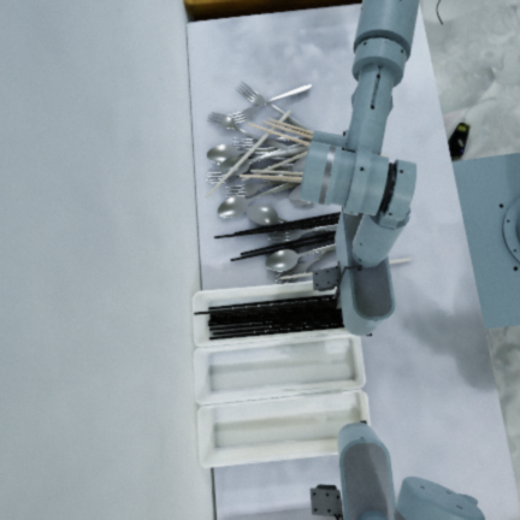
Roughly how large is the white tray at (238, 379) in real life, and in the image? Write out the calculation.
Actual size ≈ 27.7 cm
Edges: (193, 377), (363, 359)
Size in the image = √((363 - 193)² + (377 - 359)²) = 171 px
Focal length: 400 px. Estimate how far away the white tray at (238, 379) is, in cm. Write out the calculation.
Depth = focal length × actual size / size in the image = 400 × 27.7 / 171 = 64.8 cm
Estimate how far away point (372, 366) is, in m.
0.70
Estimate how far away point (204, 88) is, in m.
0.81
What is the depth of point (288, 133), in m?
0.79
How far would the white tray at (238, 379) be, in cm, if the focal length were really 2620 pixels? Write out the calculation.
Depth = focal length × actual size / size in the image = 2620 × 27.7 / 171 = 424.4 cm
